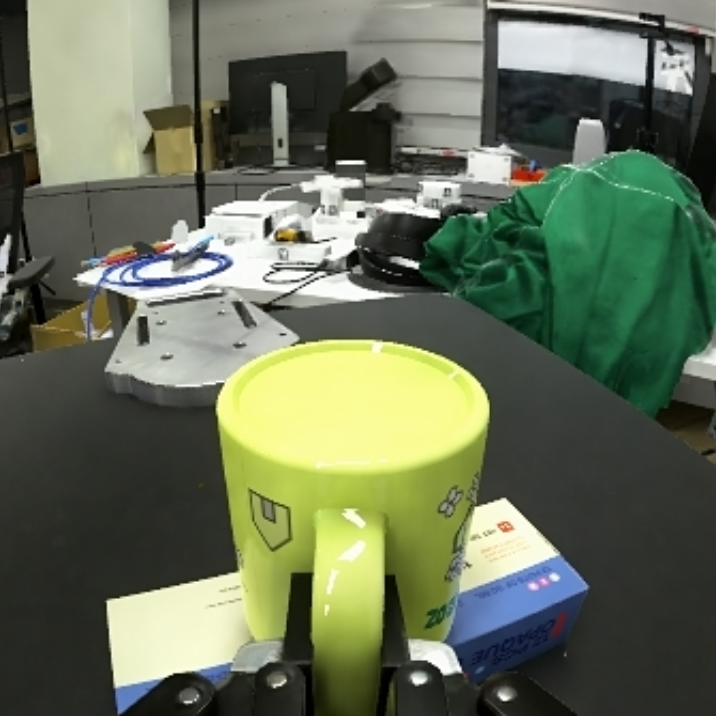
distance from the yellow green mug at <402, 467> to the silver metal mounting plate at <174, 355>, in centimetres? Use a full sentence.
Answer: The yellow green mug at <402, 467> and the silver metal mounting plate at <174, 355> are 40.6 cm apart.
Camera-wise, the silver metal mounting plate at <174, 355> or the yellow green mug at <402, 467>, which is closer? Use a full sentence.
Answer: In this photo, of the silver metal mounting plate at <174, 355> and the yellow green mug at <402, 467>, the one closer to the camera is the yellow green mug.
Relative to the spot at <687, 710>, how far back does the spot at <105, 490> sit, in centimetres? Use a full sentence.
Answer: The distance from the camera to the spot at <105, 490> exceeds that to the spot at <687, 710> by 15.2 cm.
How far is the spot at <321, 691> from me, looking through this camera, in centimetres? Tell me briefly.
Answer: The spot at <321, 691> sits 11.6 cm from the camera.
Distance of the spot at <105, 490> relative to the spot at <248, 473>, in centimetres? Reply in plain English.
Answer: Straight-line distance, the spot at <248, 473> to the spot at <105, 490>: 24.9 cm.
